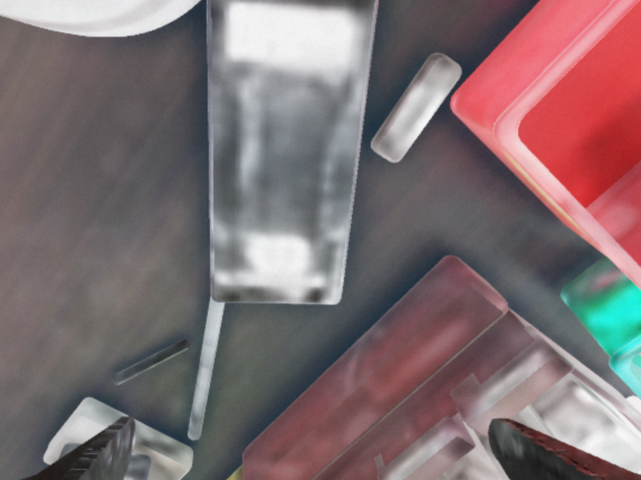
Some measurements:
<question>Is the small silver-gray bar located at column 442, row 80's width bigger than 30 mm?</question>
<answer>No.</answer>
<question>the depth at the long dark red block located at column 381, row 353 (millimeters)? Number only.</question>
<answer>204</answer>
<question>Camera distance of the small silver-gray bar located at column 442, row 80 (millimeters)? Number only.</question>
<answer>169</answer>
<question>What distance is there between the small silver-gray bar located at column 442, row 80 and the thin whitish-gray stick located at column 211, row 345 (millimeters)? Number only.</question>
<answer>142</answer>
